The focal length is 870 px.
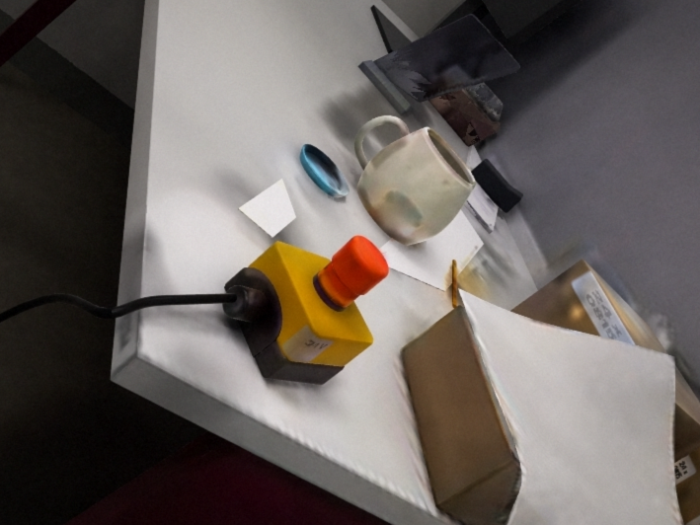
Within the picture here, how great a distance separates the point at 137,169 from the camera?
689 millimetres

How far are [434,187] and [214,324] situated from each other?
0.426m

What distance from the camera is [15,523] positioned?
4.225 feet

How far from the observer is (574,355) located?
812 millimetres

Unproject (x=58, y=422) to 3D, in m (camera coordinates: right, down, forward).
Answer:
(-0.499, 0.275, 1.477)

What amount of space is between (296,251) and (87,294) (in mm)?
1214

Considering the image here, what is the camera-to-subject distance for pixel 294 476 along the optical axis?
0.621 metres

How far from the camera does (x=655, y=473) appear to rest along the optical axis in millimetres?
814

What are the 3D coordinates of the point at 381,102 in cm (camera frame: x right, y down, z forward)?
(5.0, -25.6, 138.3)

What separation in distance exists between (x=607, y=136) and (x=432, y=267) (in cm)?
57.0

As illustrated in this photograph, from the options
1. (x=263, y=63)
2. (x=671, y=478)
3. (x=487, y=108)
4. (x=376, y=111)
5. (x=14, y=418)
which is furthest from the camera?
(x=487, y=108)

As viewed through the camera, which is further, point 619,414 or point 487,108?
point 487,108

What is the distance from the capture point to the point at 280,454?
59.6cm

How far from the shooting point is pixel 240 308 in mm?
599

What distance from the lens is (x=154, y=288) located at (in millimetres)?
574

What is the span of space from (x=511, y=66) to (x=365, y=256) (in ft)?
2.958

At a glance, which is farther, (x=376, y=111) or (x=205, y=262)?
(x=376, y=111)
